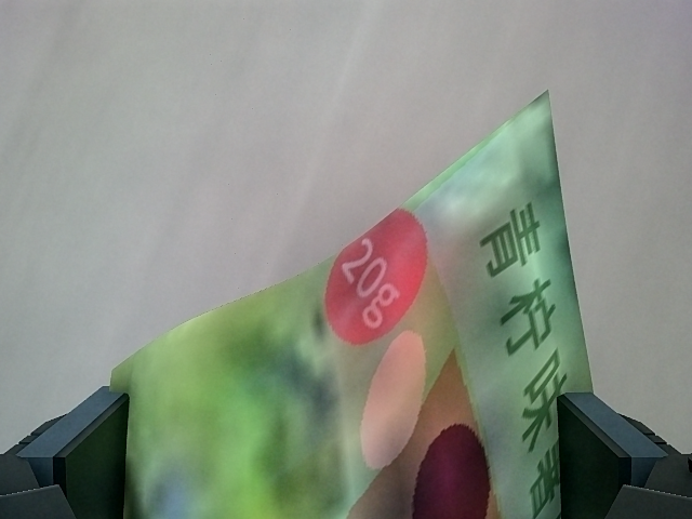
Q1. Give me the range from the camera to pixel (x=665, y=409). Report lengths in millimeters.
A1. 229 millimeters

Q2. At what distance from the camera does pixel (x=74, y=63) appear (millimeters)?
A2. 246 millimeters

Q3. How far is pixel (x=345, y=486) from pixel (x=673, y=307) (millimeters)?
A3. 166 millimeters

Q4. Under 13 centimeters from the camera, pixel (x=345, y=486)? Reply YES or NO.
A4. YES

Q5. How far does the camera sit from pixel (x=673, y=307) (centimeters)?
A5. 23.3 centimeters

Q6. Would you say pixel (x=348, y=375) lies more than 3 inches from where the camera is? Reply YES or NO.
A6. YES

